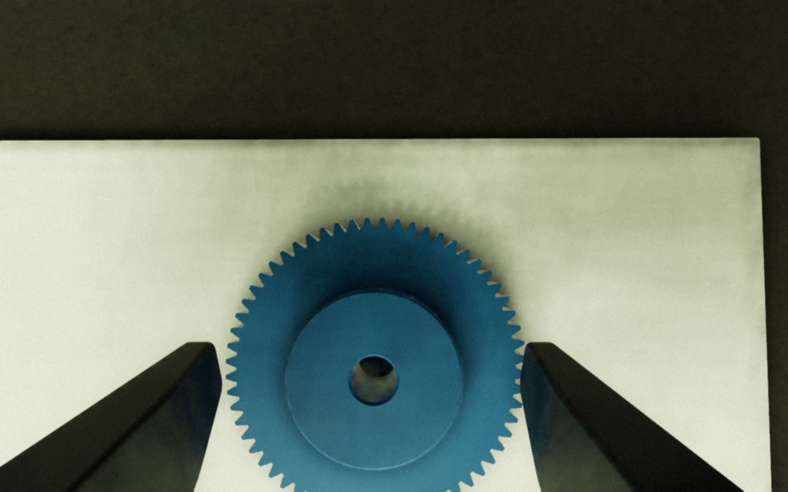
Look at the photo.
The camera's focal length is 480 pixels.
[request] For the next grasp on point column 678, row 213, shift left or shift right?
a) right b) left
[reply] a) right
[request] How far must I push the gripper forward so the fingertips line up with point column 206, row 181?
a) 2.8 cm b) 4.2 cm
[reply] b) 4.2 cm
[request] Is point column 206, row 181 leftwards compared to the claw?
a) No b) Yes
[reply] b) Yes
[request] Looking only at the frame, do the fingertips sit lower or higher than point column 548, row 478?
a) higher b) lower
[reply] a) higher
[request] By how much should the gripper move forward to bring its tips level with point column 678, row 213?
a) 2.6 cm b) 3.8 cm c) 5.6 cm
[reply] b) 3.8 cm
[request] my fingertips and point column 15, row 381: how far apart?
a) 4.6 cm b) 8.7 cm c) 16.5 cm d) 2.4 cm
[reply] b) 8.7 cm
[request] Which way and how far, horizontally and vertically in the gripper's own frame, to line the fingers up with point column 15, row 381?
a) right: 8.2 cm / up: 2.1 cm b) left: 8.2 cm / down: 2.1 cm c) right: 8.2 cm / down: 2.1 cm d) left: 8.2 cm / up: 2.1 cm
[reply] b) left: 8.2 cm / down: 2.1 cm
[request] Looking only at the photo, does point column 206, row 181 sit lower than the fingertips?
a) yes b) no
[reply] b) no
